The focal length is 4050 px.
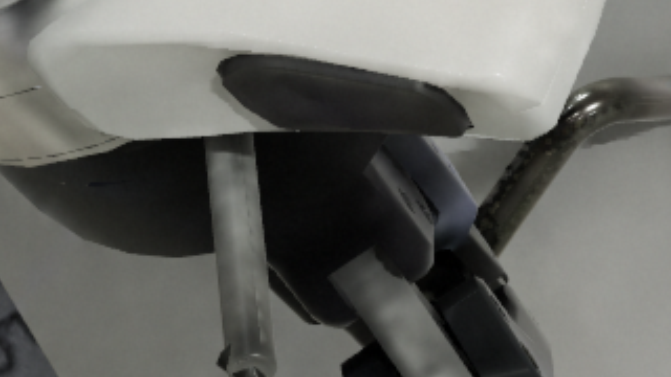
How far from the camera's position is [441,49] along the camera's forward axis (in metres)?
0.516

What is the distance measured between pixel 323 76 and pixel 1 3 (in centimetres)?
4.2

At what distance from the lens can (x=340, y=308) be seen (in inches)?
24.29

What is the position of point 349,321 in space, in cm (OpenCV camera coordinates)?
(0.2, 2.0, 62.1)

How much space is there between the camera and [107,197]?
23.07 inches

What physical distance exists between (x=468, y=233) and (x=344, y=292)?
0.053m

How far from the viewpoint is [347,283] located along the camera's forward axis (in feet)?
2.035

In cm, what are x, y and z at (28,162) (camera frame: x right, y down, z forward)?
(-4.2, -0.4, 55.7)

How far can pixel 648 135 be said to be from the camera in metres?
0.710

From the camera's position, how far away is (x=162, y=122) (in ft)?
1.782

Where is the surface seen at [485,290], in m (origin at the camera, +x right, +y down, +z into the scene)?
(0.023, 0.016, 0.626)

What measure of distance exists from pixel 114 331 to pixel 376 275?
218mm

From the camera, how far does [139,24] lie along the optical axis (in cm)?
52.0

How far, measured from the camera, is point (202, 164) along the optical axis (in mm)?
579

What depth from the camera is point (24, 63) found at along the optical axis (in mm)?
529
